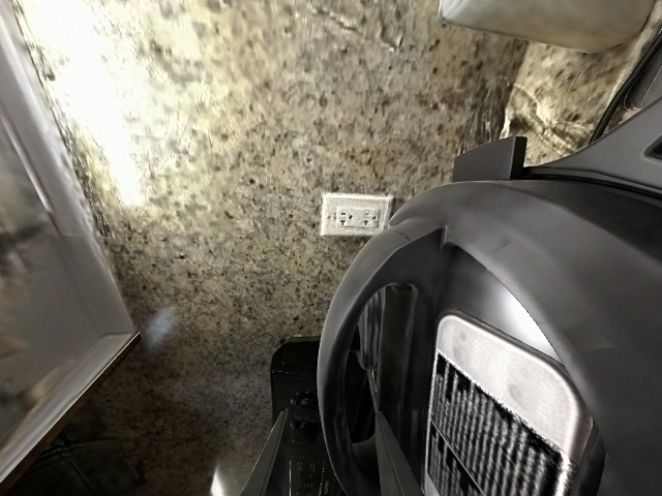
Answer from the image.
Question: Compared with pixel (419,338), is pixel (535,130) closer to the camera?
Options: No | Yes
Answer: No

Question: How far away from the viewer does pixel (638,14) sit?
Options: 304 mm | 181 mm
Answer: 181 mm

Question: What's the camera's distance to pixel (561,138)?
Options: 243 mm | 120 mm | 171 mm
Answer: 243 mm

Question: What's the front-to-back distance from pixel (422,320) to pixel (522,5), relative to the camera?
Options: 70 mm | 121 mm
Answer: 70 mm

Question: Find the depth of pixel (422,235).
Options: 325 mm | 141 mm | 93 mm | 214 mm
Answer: 93 mm

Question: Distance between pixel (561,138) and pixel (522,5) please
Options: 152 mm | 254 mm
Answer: 152 mm

